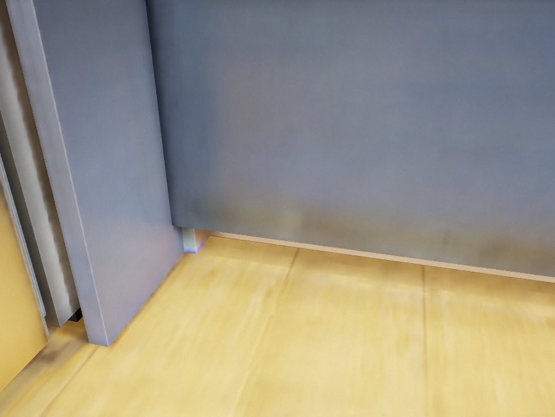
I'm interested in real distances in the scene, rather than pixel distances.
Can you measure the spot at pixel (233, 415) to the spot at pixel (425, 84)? around 28.9cm
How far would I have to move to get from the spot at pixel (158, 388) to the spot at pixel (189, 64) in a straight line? around 26.9cm
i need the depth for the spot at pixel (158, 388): around 36.3cm
